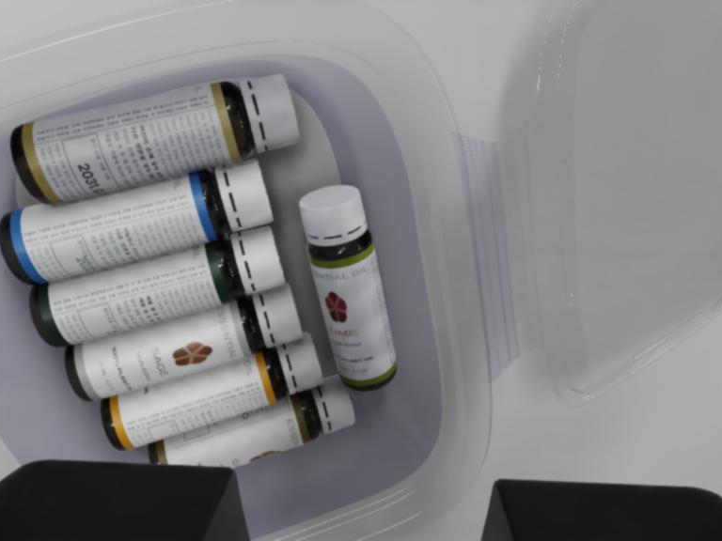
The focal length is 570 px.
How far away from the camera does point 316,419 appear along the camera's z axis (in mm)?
223

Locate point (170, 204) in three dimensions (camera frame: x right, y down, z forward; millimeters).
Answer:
(-57, -20, 170)

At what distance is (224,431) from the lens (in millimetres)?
215

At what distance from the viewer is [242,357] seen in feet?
0.662

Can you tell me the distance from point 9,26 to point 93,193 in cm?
5.1

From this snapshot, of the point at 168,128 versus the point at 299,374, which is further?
the point at 299,374

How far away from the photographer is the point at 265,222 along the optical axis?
0.184m

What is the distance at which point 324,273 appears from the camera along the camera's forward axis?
196 mm

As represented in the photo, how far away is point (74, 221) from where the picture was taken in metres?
0.167

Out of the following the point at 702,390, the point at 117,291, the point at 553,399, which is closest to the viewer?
the point at 117,291

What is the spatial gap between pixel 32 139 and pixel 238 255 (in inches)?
2.58

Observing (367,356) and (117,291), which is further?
(367,356)

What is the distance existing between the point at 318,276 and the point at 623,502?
0.522ft

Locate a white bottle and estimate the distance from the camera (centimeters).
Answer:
(341, 275), 19.4 centimeters

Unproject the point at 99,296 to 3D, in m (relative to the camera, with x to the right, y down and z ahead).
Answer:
(-0.082, 0.008, 0.178)

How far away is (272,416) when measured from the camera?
219 millimetres

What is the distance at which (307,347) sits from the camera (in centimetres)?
21.3

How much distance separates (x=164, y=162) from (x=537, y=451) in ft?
0.798
